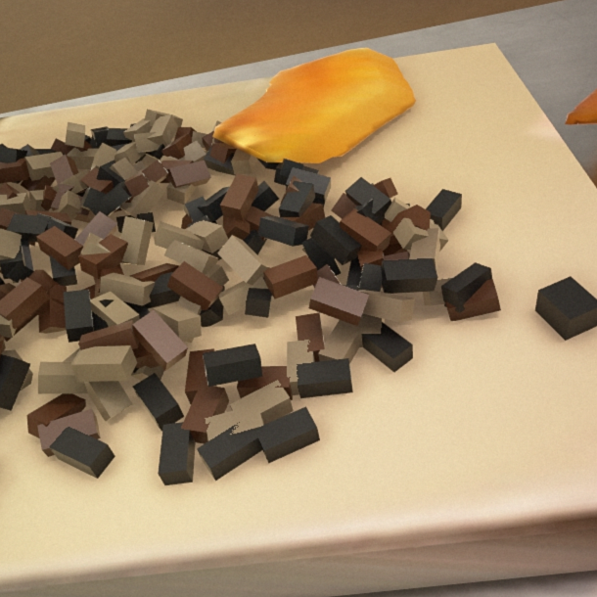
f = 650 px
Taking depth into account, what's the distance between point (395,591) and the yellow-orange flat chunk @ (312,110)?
6 inches
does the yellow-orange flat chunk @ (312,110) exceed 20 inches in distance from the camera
No
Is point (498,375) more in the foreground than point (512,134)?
Yes
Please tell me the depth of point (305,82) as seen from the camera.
9 inches
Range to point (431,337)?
6 inches
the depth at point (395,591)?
5 inches
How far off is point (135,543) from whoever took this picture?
5 inches
